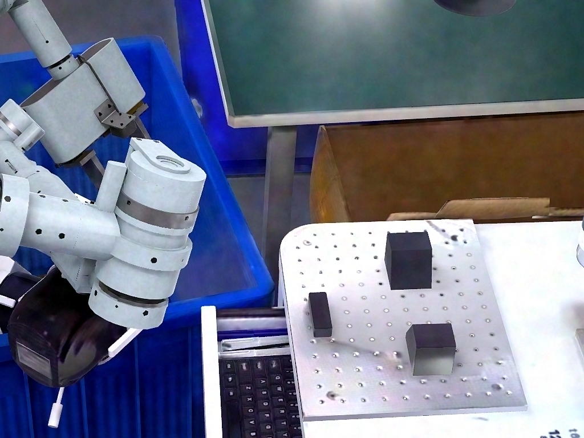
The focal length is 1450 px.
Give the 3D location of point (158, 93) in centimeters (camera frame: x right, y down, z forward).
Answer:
(-23.0, -21.6, 250.1)

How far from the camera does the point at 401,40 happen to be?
2.315 meters

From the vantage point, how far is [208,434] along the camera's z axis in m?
1.695

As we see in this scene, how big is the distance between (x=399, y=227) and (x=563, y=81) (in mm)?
476

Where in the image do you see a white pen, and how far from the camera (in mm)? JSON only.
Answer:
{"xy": [234, 345], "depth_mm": 1850}

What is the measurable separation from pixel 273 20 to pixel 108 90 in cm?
60.3

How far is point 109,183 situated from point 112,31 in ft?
8.482

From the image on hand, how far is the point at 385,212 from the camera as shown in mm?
2404

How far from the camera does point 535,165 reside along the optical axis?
93.79 inches

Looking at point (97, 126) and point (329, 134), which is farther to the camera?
point (329, 134)

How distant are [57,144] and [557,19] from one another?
0.993 metres

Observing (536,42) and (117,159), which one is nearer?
(536,42)

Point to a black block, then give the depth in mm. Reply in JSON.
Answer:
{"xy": [400, 258], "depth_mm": 1829}

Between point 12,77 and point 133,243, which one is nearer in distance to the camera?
point 133,243

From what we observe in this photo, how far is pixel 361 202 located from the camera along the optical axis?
93.83 inches

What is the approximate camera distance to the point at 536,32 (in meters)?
2.354

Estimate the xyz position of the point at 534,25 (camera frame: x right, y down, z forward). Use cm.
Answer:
(39.5, -31.5, 237.0)

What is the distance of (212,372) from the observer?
5.813 feet

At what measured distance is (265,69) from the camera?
222.8 centimetres
